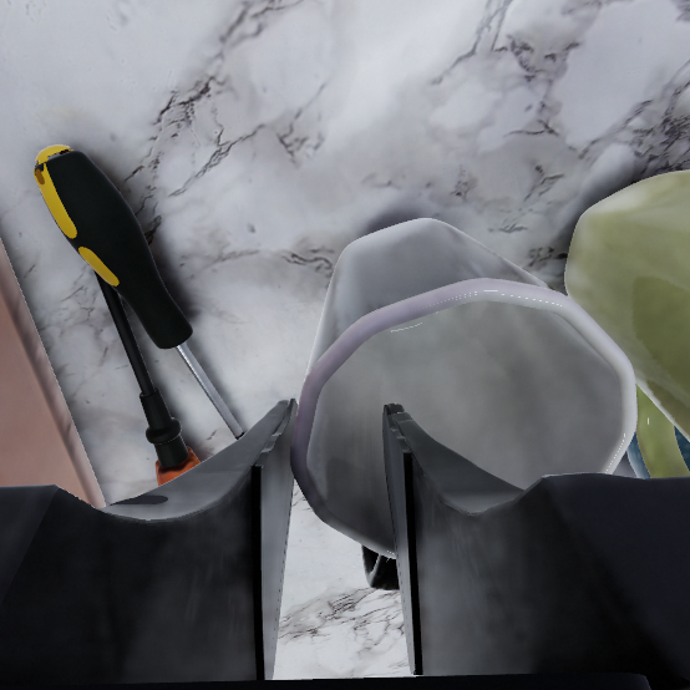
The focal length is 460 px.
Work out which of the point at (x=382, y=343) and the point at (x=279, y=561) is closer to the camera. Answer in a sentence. Between the point at (x=382, y=343) and the point at (x=279, y=561), the one closer to the camera is the point at (x=279, y=561).
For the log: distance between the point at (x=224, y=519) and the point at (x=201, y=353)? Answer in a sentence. From the point at (x=224, y=519) to the point at (x=201, y=353) it is 162 millimetres.
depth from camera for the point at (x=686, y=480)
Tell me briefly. The point at (x=686, y=480) is at a depth of 33 millimetres.
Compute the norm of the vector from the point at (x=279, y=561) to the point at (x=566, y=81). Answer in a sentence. The real-world distance between the point at (x=279, y=561) and the point at (x=566, y=81) is approximately 195 millimetres.
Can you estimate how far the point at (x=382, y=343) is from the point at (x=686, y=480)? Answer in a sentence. From the point at (x=686, y=480) to the point at (x=382, y=343) it is 174 millimetres.
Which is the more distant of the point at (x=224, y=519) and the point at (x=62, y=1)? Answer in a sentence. In terms of distance to the camera, between the point at (x=224, y=519) and the point at (x=62, y=1) the larger belongs to the point at (x=62, y=1).
